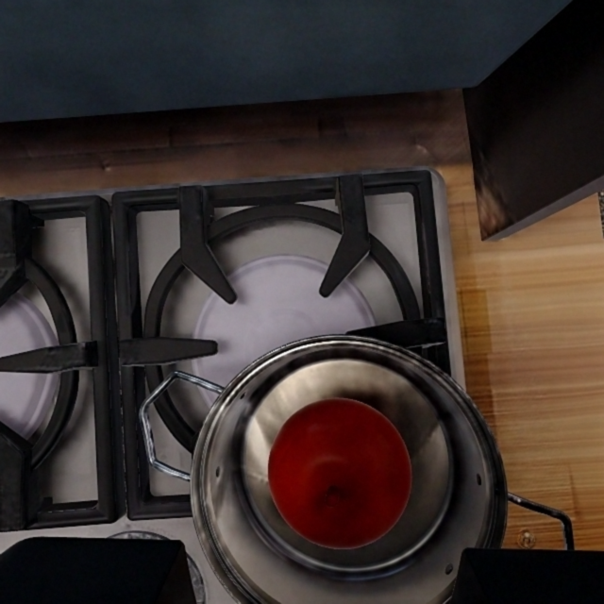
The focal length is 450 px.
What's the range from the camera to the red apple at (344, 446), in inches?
5.2 in
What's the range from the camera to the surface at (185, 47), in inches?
4.6 in
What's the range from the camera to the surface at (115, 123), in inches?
8.4 in
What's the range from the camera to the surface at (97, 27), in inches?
4.1 in
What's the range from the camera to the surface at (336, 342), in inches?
5.7 in
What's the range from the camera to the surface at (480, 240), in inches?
8.1 in
